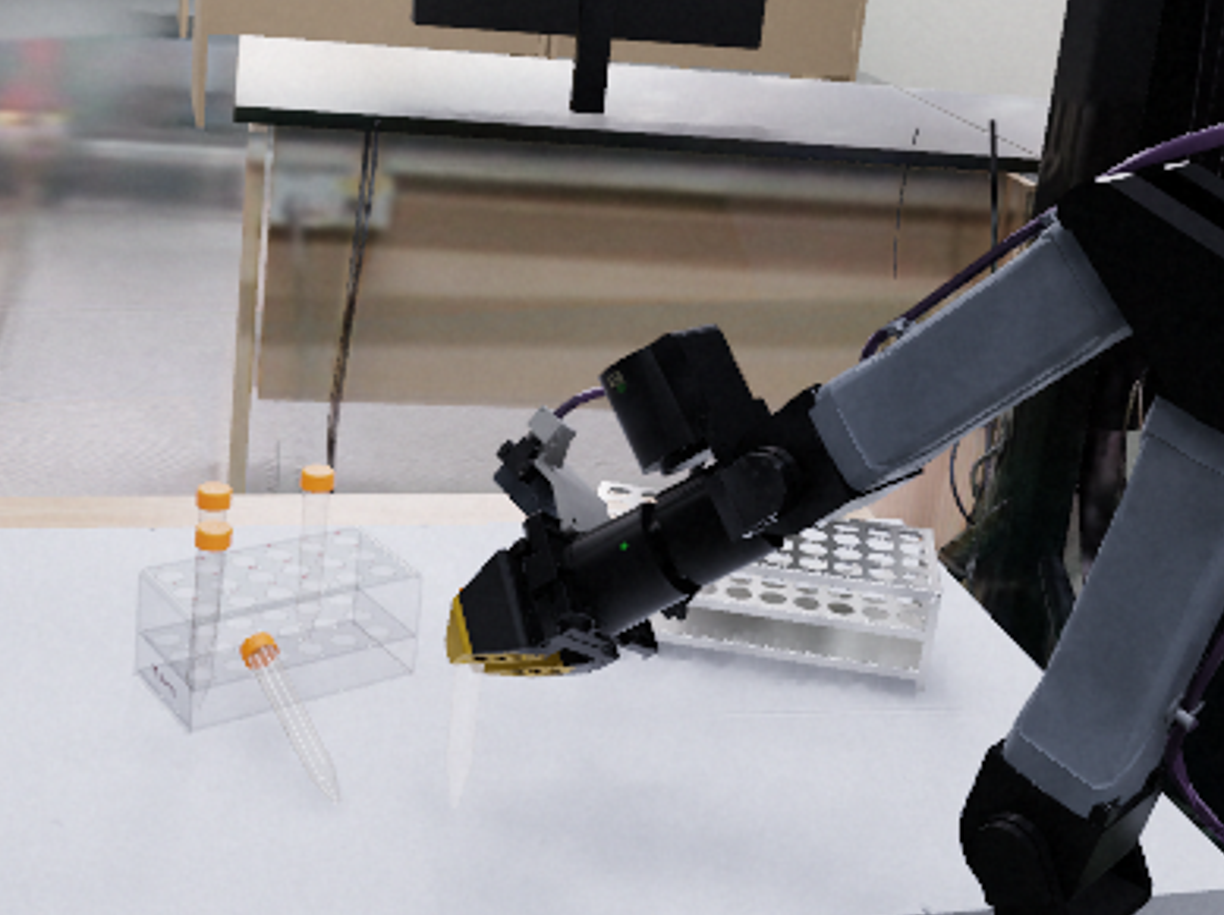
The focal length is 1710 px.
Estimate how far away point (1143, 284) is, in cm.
69.7
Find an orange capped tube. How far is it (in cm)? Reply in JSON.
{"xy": [297, 731], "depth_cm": 97.5}
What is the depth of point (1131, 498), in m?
0.734
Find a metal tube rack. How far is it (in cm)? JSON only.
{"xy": [825, 624], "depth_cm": 115.0}
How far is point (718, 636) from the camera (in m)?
1.166
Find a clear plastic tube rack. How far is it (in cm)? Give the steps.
Location: (158, 643)
Edge pixels: (135, 657), (421, 600)
Size in pixels = sqrt((421 - 135)^2 + (657 - 600)^2) = 292 px
Physical size ≈ 17.5 cm
Distance = focal length * physical size / size in pixels = 1710 * 17.5 / 292 = 102.5 cm
